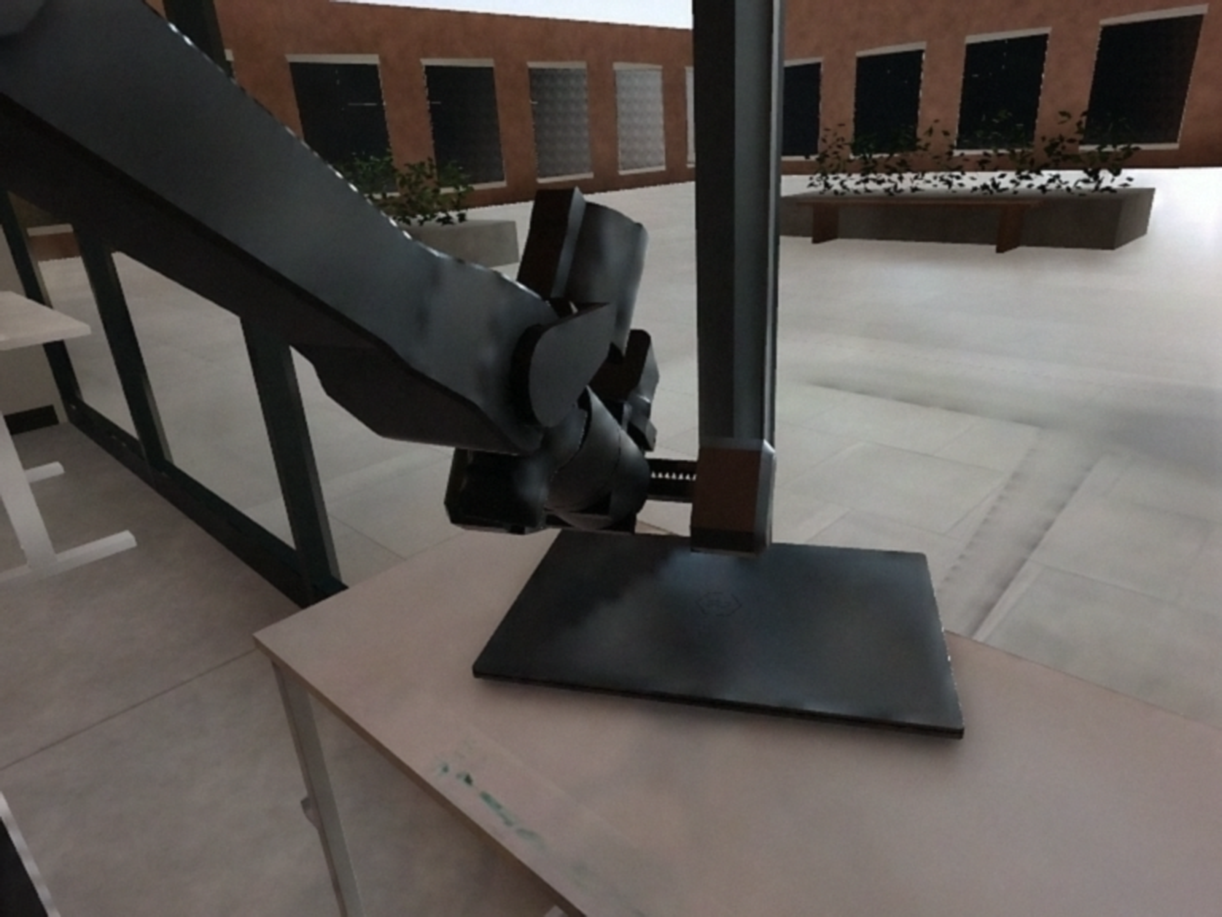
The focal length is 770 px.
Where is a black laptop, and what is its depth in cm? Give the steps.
Position in the image: (831, 651)
Edges: (520, 593), (946, 647)
Size in pixels = √((946 − 520)² + (647 − 593)²) = 429 px
Physical size ≈ 37.1 cm
Distance = focal length × physical size ÷ size in pixels = 770 × 37.1 ÷ 429 = 66.6 cm
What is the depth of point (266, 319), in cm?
21.0
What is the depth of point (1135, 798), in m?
0.499
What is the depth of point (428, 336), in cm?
23.0
